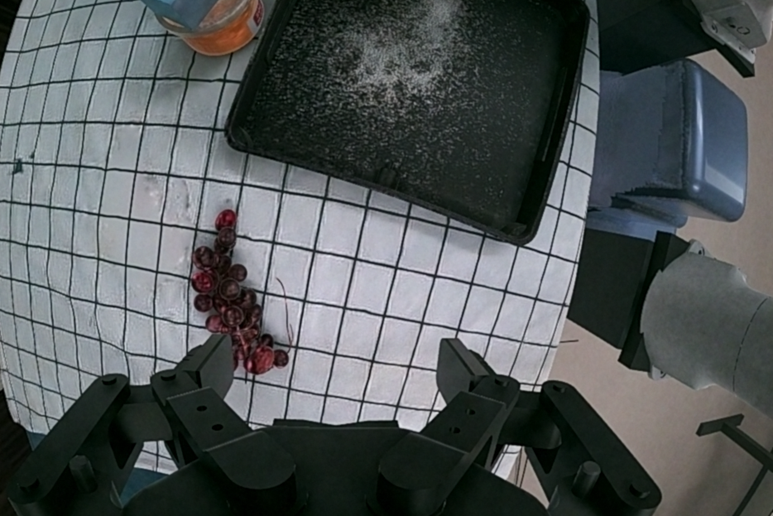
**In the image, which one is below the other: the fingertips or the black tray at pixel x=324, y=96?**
the fingertips

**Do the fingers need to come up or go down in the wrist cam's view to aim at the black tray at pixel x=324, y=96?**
up

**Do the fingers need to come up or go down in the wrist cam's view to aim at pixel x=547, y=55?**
up

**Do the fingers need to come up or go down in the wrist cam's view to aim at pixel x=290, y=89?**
up

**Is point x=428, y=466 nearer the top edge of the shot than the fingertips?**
no

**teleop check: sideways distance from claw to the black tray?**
left by 0.9 cm

